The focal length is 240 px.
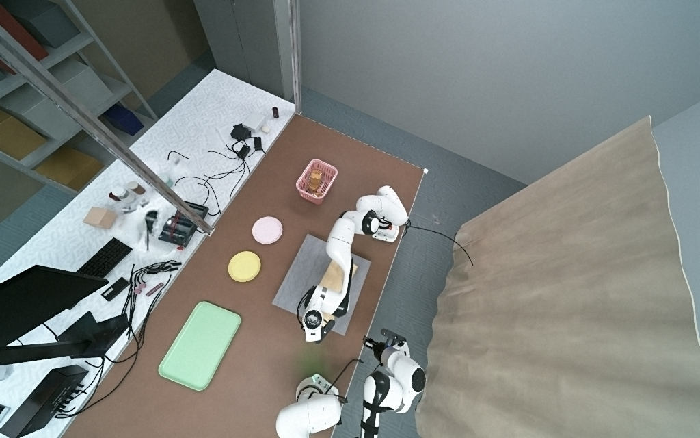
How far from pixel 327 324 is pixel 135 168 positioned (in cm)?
97.6

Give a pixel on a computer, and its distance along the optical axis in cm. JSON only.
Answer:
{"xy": [17, 425], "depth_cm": 98.5}

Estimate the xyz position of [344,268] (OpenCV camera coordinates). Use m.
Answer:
(-0.025, 0.215, 1.034)

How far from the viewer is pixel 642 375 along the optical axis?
1.935ft

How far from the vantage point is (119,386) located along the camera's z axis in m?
1.175

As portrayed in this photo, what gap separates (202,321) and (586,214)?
1869mm

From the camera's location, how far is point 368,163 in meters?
1.934

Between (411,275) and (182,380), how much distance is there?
6.310 feet

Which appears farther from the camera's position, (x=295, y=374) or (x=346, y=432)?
(x=346, y=432)

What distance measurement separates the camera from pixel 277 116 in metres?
1.945

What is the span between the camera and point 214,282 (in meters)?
1.421

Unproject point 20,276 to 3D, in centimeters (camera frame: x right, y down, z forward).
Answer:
(-125.2, 21.7, 90.6)

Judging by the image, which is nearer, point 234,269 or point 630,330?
point 630,330

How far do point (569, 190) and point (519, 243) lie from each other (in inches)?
12.01

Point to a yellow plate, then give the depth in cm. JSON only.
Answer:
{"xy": [247, 268], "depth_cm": 147.5}

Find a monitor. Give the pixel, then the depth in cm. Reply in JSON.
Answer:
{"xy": [23, 293], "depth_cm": 95.5}

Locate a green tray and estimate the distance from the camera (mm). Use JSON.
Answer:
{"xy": [193, 339], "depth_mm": 1293}

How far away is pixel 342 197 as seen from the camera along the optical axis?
1778 millimetres

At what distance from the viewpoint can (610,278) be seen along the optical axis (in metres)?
0.735

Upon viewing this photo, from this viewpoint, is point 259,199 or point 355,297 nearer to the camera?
point 355,297

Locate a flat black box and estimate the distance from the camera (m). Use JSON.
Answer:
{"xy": [113, 288], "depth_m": 1.314}

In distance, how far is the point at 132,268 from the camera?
4.510ft
